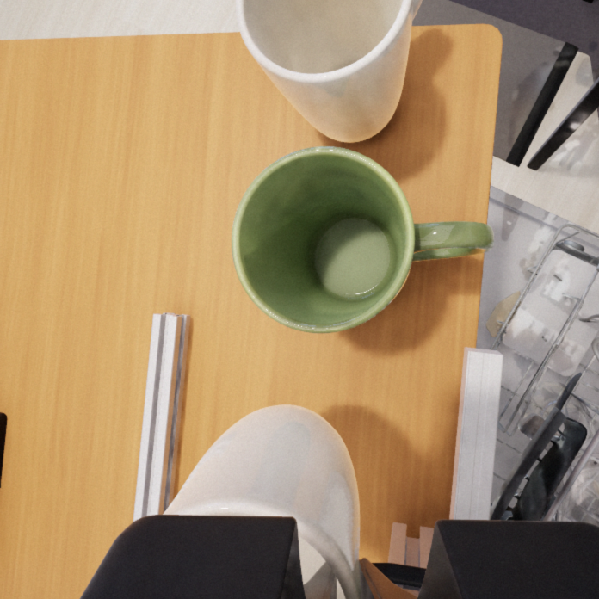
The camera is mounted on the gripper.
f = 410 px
1. Give the lateral move that would center the gripper on the green cup at pixel <320, 207>.
0.6in left
2. Please report the distance between the fingertips and the dishwasher rack at pixel <546, 483>.
10.8in
3. Along the gripper's pointing direction, how far is the fingertip plane from the green cup at pixel <320, 207>?
6.1in
4. Estimate the vertical offset, in the tool frame, from the end-effector axis to the green cup at pixel <320, 207>.
4.1in up
